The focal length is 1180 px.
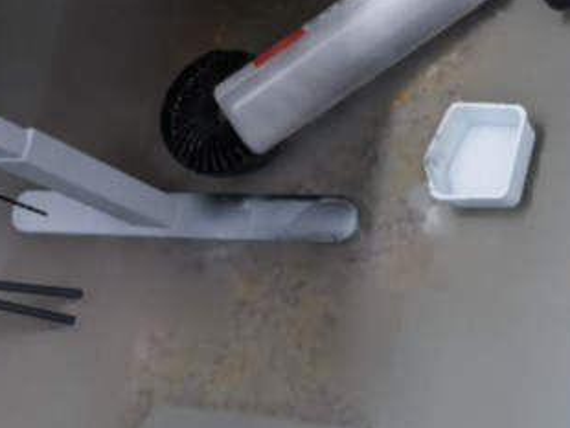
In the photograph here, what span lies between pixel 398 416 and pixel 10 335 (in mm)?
733

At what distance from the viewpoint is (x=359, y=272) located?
5.625 feet

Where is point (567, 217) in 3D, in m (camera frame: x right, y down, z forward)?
(0.376, 0.005, 1.586)

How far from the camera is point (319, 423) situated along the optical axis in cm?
168.2

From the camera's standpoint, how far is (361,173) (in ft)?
5.764

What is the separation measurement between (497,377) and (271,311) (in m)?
0.365

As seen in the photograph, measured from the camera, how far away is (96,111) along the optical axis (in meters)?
2.049

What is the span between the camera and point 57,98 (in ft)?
6.901

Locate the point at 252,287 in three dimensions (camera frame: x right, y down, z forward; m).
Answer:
(-0.049, 0.112, 1.796)

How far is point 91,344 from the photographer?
6.290 ft

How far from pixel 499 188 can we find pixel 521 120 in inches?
4.35

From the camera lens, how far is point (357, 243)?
172.9 cm

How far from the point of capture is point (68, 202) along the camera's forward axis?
1.980 metres

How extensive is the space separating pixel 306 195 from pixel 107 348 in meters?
0.424

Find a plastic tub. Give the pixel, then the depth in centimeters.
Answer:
(471,164), 167.0 centimeters
